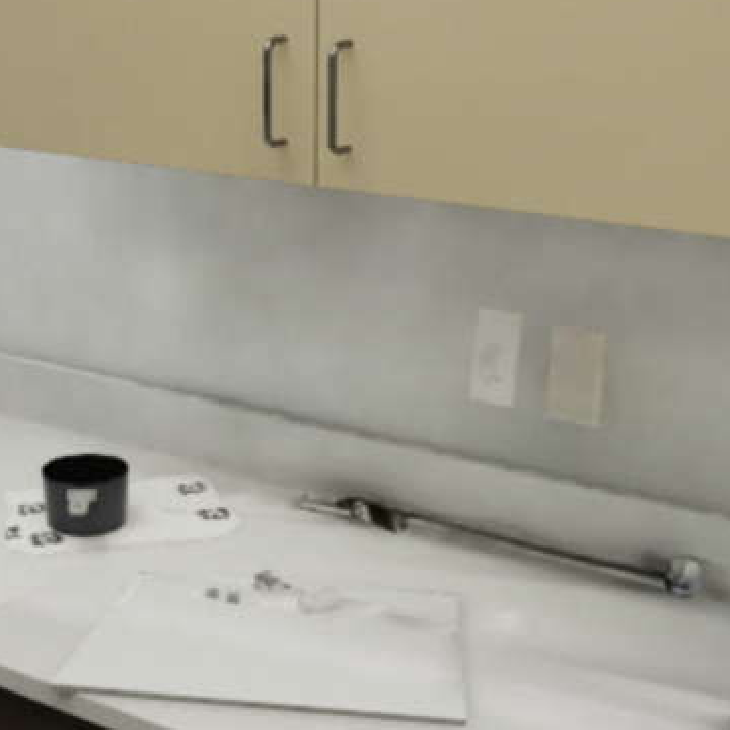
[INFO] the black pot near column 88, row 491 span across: 0.11 m
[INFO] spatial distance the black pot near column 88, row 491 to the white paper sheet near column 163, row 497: 0.19 m
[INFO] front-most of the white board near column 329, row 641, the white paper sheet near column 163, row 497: the white board
